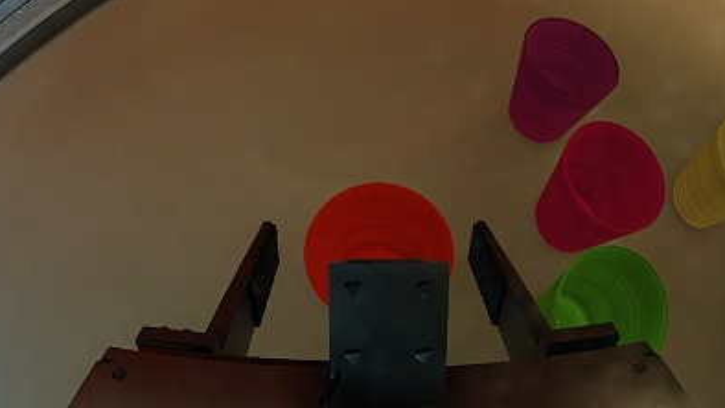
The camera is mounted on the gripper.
If I want the fingers aimed exactly at the purple plastic cup @ (569,48), how do I shift them without going forward?
right by 15.9 centimeters and up by 8.9 centimeters
What planar nudge makes the fingers point straight at the pink plastic cup @ (628,182)?
right by 18.1 centimeters and up by 0.6 centimeters
Want to know: point (282,46) or point (667,179), nearer the gripper tips?
point (282,46)
How far must the jaws travel forward to reach the level of the pink plastic cup @ (628,182)?
6.1 centimeters
From the tips of the fingers, how far is it to point (287,0)?
30.0 centimeters
